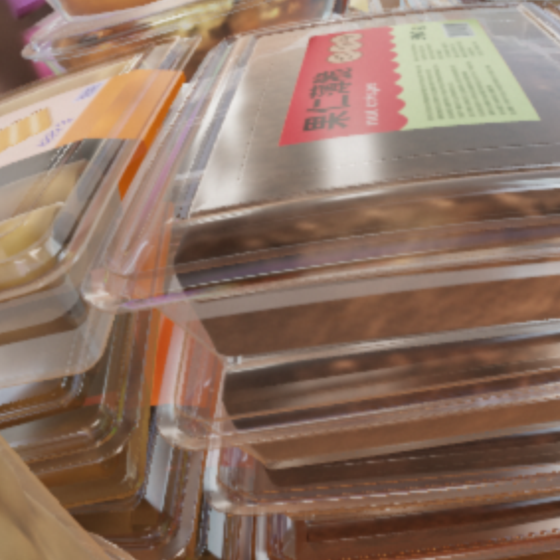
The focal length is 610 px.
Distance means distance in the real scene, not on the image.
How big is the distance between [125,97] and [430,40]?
12.1 cm

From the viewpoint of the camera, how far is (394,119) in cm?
17.3

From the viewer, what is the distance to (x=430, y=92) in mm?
186

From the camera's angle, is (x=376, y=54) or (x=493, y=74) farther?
(x=376, y=54)

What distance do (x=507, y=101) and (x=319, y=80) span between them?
2.79 inches

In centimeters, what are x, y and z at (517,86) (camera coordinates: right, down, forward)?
(7.3, -6.5, 18.0)

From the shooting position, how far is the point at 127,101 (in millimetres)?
219

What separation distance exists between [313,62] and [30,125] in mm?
114

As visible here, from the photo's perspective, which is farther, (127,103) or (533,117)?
(127,103)

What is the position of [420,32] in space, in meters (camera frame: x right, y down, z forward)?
(0.056, -0.108, 0.243)

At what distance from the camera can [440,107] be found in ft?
0.573

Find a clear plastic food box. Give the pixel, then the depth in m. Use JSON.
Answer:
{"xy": [424, 380], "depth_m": 0.169}

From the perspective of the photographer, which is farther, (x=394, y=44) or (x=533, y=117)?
(x=394, y=44)

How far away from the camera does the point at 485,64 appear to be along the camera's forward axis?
200mm

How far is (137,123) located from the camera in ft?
0.668

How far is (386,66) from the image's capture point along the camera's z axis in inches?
8.40

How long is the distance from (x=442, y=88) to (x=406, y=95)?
1.2 cm

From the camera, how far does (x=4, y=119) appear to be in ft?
0.830
